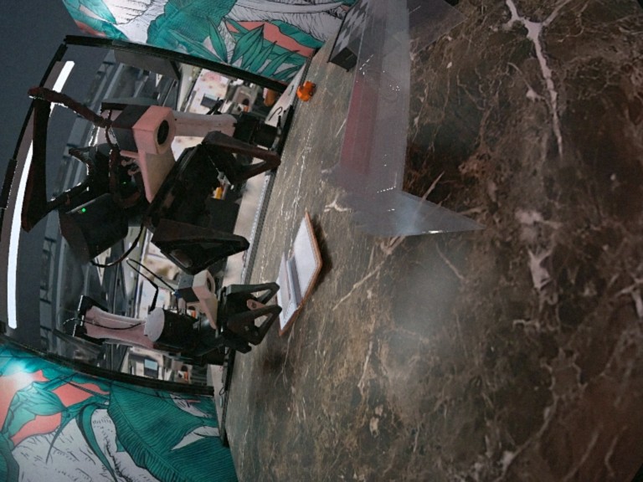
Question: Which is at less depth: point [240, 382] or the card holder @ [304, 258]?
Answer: Of point [240, 382] and the card holder @ [304, 258], the one in front from the camera's view is the card holder @ [304, 258].

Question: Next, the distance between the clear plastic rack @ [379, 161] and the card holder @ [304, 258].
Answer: The vector from the clear plastic rack @ [379, 161] to the card holder @ [304, 258] has a length of 245 millimetres.

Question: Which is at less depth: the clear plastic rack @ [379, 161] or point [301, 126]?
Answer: Out of the clear plastic rack @ [379, 161] and point [301, 126], closest to the camera is the clear plastic rack @ [379, 161].

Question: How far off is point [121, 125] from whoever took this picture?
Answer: From where the picture was taken, point [121, 125] is about 162 millimetres away.

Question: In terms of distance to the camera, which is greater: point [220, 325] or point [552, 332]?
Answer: Of point [220, 325] and point [552, 332], the more remote from the camera is point [220, 325].

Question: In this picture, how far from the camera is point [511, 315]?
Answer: The range from the camera to point [511, 315] is 113 millimetres.

